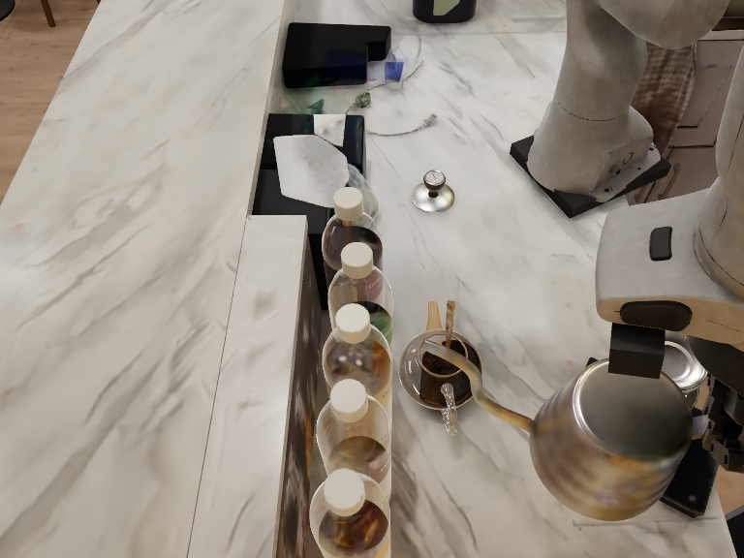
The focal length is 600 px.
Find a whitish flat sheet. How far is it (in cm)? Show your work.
Location: (323, 168)
Opposite edges: (277, 164), (346, 159)
Size in pixels = √((346 - 277)² + (164 - 159)²) = 69 px
Real size ≈ 9.3 cm
Distance = focal length × real size / size in pixels = 600 × 9.3 / 69 = 80.9 cm
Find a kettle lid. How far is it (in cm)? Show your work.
Location: (431, 188)
Opposite edges: (423, 179), (441, 212)
Size in pixels = √((441 - 423)² + (212 - 179)²) = 38 px
Real size ≈ 6.3 cm
Distance = focal length × real size / size in pixels = 600 × 6.3 / 38 = 99.5 cm
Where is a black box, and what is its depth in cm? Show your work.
Location: (322, 48)
Opposite edges: (284, 55), (387, 55)
Size in pixels = 387 - 284 = 103 px
Real size ≈ 20.7 cm
Distance = focal length × real size / size in pixels = 600 × 20.7 / 103 = 120.6 cm
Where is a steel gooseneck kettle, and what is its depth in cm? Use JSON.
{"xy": [585, 465], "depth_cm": 44.2}
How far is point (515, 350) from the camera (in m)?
0.835
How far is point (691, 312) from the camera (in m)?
0.281
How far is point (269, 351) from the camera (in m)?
0.598
